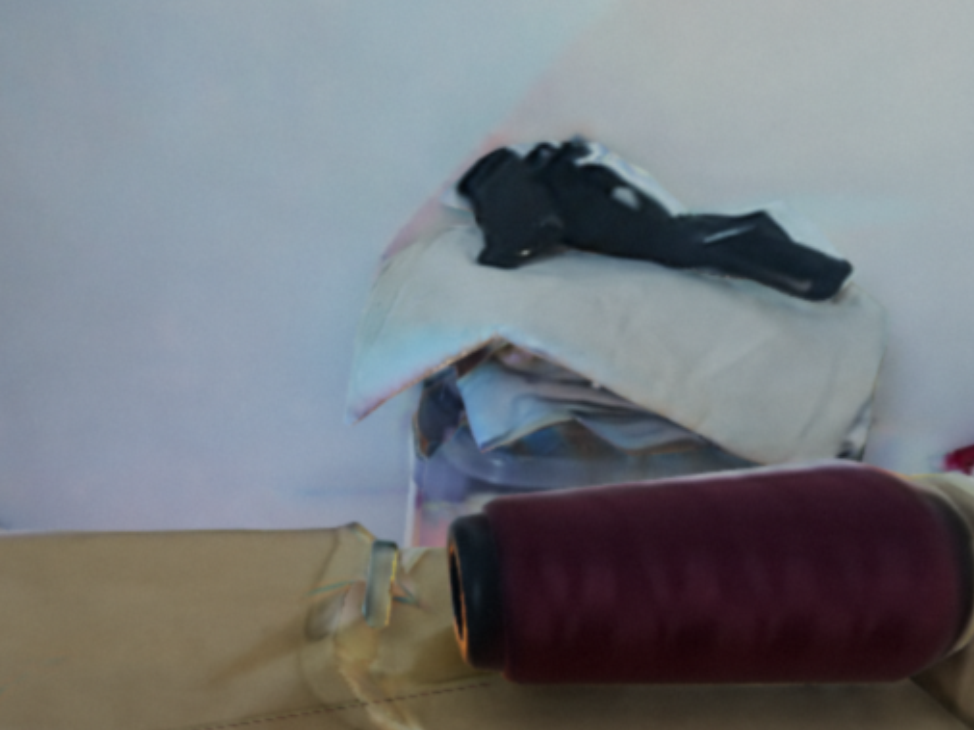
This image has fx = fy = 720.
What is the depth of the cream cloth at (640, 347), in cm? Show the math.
True span ≈ 26.0 cm
Endpoints: (358, 321), (879, 370)
Span in the image = √((879 - 358)² + (370 - 321)²) = 523 px
Distance from the camera = focal length · true span / span in the image = 720 · 26.0 / 523 = 35.8 cm
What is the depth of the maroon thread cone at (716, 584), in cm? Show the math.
True span ≈ 4.9 cm
Endpoints: (714, 471), (718, 685)
Span in the image = √((718 - 714)² + (685 - 471)²) = 214 px
Distance from the camera = focal length · true span / span in the image = 720 · 4.9 / 214 = 16.5 cm
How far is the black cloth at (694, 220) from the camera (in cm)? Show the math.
True span ≈ 20.9 cm
Endpoints: (464, 175), (837, 248)
Span in the image = √((837 - 464)² + (248 - 175)²) = 380 px
Distance from the camera = focal length · true span / span in the image = 720 · 20.9 / 380 = 39.6 cm
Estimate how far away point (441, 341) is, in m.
0.32
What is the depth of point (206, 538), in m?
0.21
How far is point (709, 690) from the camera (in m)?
0.18
